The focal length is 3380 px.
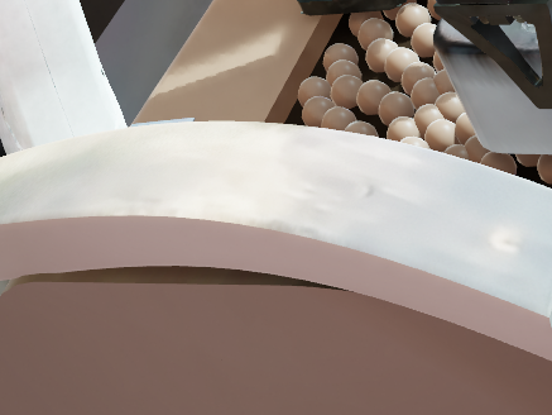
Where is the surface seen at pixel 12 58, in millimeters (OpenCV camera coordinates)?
(-125, -70, 1604)

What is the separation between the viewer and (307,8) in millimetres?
1946

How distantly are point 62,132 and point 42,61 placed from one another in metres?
0.038

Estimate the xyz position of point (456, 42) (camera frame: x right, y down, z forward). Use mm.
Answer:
(93, -85, 1737)

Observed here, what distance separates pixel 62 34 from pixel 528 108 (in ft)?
0.866

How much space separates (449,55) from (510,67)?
4.3cm

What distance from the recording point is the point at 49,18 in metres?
1.602

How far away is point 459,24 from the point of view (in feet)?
5.545

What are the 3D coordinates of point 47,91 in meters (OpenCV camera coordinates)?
(-0.110, -0.055, 1.618)

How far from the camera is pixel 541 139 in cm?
174.4

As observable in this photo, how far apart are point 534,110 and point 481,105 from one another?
3.1 cm

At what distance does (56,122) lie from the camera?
63.95 inches

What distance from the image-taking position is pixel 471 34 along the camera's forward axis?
5.556 ft

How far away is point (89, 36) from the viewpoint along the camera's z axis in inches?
63.73

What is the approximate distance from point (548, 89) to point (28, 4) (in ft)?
0.915

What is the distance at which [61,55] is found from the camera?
161.3 cm

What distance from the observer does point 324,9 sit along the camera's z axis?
194.2 centimetres

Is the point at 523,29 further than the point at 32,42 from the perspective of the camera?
Yes

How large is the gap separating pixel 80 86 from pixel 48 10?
0.044 m
